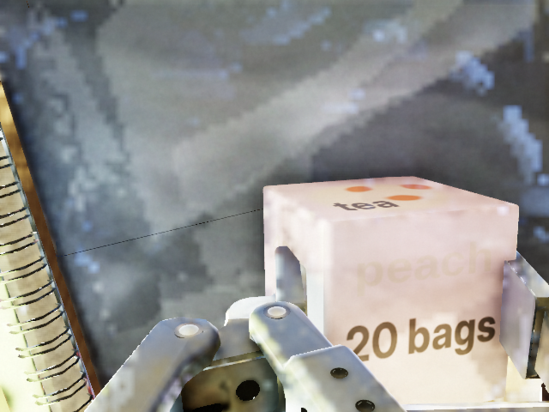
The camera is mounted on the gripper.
What's the distance to the spot at pixel x=62, y=263 from the camera position in cm?

20.2 centimeters

Estimate how far from the lens the spot at pixel x=177, y=39 is. I need it in cm.

18.7 centimeters

The spot at pixel x=330, y=65 is how far from the spot at pixel x=540, y=92 in cm?

7.0 centimeters

Find the distance between the spot at pixel x=540, y=92 and the camera. I need it in cm.

19.0 centimeters

More than 10 centimeters between the camera and the spot at pixel x=60, y=153?

yes

How far is the spot at pixel x=160, y=21 from where the picture was taken in cm?

18.6 centimeters

So how far away from us is the spot at pixel x=418, y=274 in this picture in cm?

14.2 centimeters

Please tell me the depth of the spot at pixel x=330, y=65 as seen from the camera. I need it in cm.

18.8 centimeters

